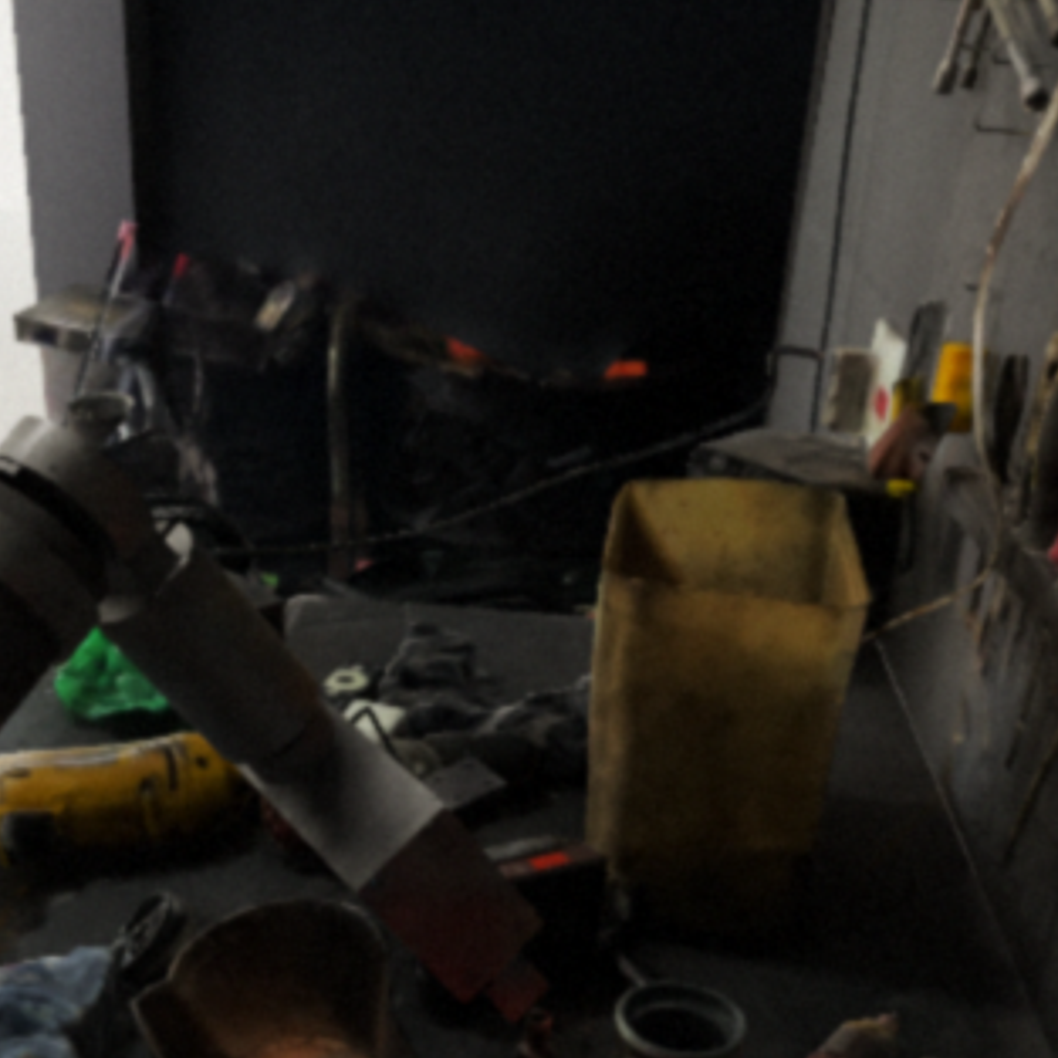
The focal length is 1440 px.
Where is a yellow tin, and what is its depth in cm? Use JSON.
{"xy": [735, 606], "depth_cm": 74.0}
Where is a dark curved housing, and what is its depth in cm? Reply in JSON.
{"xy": [255, 981], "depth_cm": 71.7}
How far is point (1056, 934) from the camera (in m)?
0.762
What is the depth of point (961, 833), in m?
0.943
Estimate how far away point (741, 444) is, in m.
1.178
